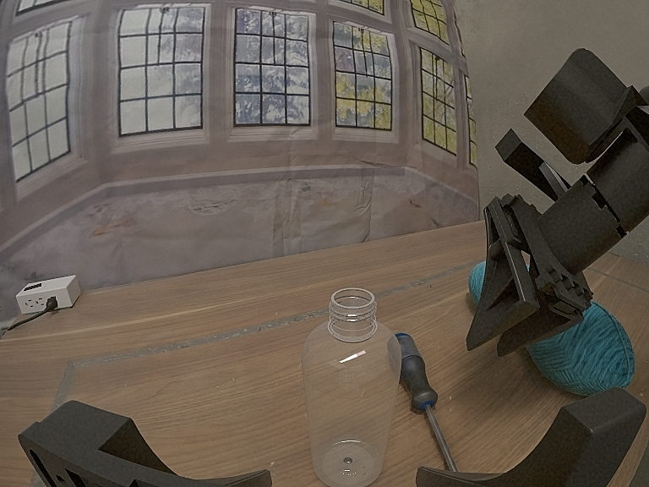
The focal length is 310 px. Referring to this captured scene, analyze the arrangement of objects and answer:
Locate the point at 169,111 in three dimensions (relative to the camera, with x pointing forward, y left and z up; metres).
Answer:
(0.504, 0.299, 0.255)

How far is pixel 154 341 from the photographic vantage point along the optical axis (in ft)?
1.281

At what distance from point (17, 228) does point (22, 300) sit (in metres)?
0.154

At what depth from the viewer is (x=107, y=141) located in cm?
46.9

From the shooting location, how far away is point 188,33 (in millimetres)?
473

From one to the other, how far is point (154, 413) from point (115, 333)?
0.678 ft

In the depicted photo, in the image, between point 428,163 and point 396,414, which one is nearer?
point 396,414

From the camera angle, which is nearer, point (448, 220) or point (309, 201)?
point (309, 201)

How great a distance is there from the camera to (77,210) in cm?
49.1

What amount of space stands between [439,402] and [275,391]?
179 mm

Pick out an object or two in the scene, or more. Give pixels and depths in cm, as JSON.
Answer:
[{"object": "clear bottle", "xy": [346, 368], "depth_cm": 15.2}, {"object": "white box", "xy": [62, 292], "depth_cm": 44.6}, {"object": "screwdriver", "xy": [426, 392], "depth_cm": 26.6}]

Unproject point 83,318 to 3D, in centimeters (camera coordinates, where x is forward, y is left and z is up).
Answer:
(43.2, 44.3, -13.7)

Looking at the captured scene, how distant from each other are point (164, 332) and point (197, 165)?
0.327 meters

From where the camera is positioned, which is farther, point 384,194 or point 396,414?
point 384,194

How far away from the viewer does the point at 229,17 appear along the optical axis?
50.0 centimetres

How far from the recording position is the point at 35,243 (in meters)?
0.451

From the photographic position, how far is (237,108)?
0.561 meters

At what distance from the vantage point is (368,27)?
2.141 ft
